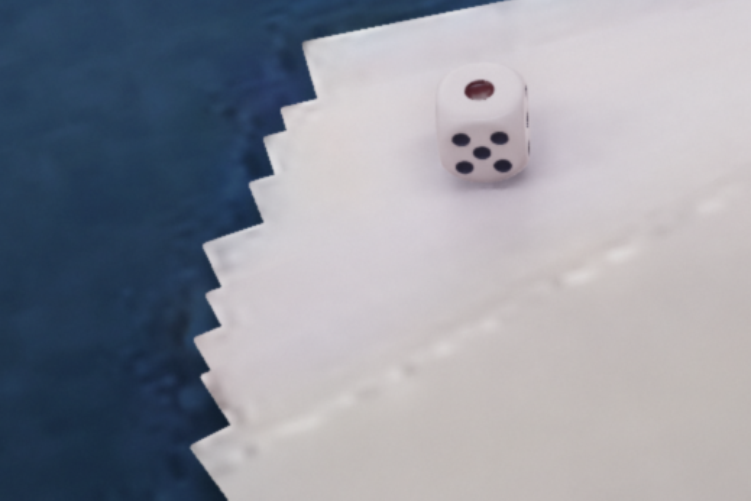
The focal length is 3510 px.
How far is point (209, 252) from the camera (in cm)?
70.3
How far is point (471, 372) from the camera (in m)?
0.67
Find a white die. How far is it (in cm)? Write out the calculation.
Position in the image: (497, 136)
Opposite edges: (483, 62), (483, 182)
Apparent size = 182 - 62 = 120 px
Real size ≈ 2.4 cm
Distance = focal length × real size / apparent size = 3510 × 2.4 / 120 = 70.2 cm
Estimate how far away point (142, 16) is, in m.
0.76
